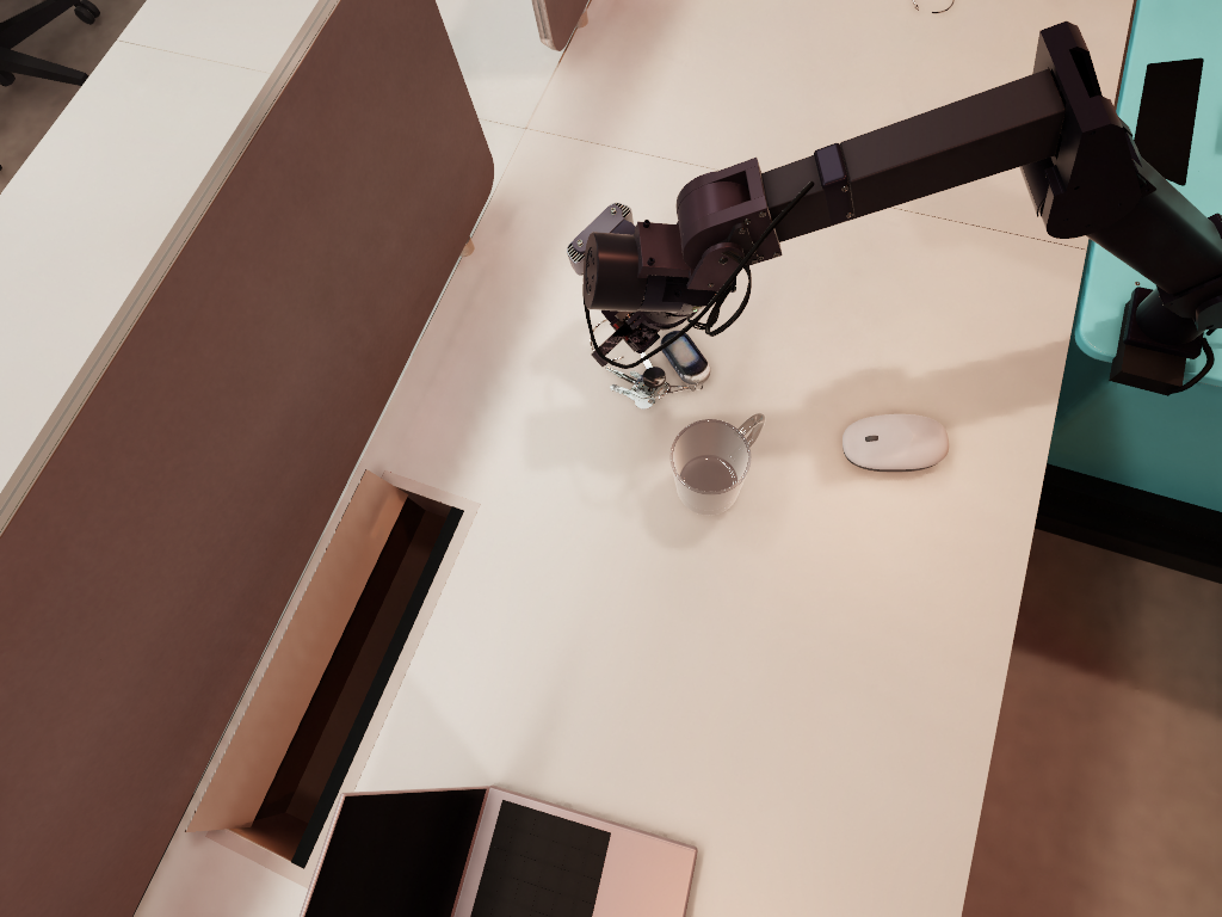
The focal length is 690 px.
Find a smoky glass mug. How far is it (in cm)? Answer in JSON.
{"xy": [705, 478], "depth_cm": 73.2}
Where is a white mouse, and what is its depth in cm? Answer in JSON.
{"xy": [914, 442], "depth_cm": 69.3}
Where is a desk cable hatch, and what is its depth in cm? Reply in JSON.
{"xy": [298, 650], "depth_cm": 70.7}
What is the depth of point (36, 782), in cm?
49.9
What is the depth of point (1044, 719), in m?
1.30
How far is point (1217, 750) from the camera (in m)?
1.25
